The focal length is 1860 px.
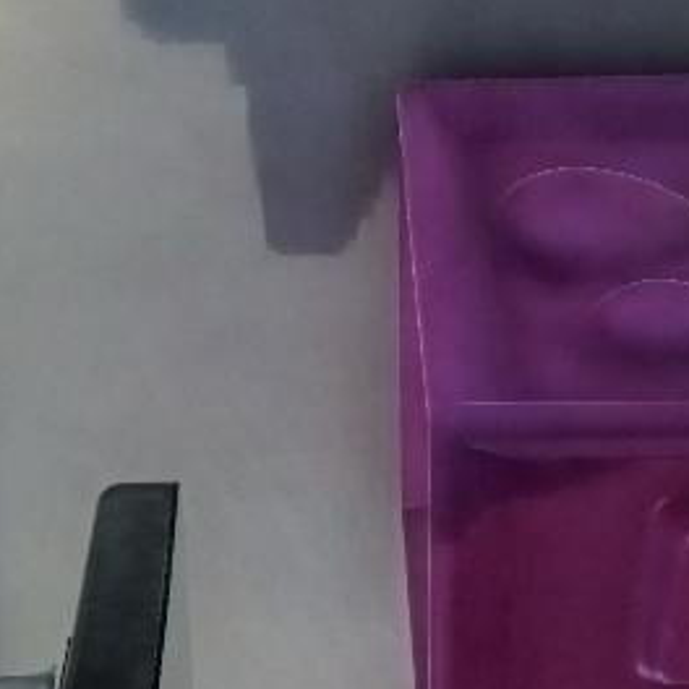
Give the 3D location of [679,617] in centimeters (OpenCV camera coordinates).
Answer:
(2.6, 2.1, 14.8)

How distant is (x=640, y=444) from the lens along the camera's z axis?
13.7cm

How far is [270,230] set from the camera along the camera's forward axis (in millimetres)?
188

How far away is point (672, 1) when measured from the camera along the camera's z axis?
17.5cm

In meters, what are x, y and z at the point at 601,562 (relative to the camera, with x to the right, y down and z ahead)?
(0.020, 0.017, 0.147)

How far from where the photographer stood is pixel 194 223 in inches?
7.39

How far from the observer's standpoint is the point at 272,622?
21.9 cm

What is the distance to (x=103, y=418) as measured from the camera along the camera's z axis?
20.2cm

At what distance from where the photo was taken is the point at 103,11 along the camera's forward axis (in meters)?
0.17

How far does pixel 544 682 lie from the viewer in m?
0.15

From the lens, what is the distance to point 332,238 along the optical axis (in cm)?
18.9

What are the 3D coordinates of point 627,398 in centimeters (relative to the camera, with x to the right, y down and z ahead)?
(2.1, 0.4, 14.3)

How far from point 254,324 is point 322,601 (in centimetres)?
3.9
